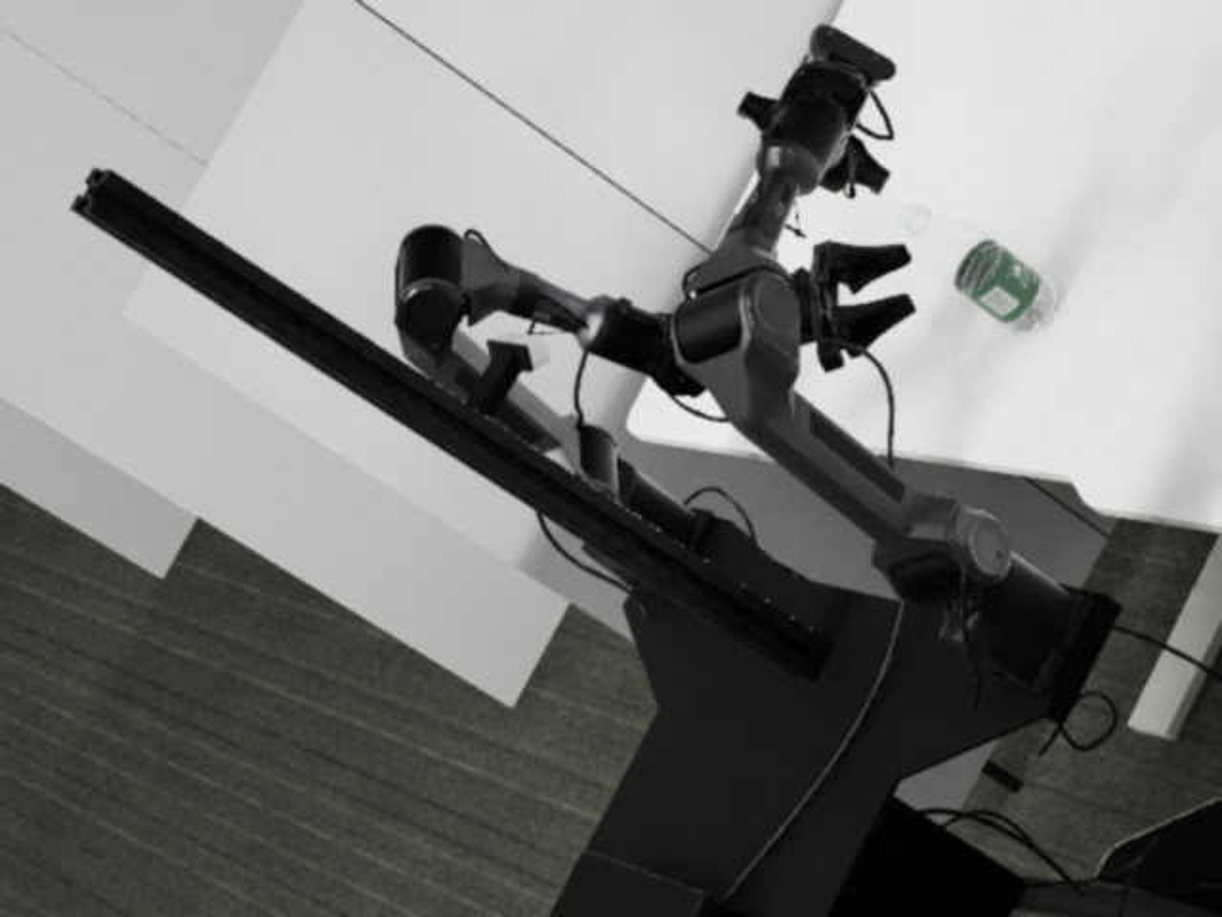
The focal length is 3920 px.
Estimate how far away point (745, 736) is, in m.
3.620
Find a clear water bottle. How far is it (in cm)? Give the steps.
Position in the image: (1011, 279)
Edges: (900, 208), (1047, 318)
Apparent size = √((1047 - 900)² + (318 - 208)²) = 184 px
Physical size ≈ 17.8 cm
Depth = focal length × physical size / apparent size = 3920 × 17.8 / 184 = 379.2 cm
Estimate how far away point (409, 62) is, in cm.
403.4
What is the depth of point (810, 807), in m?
3.487
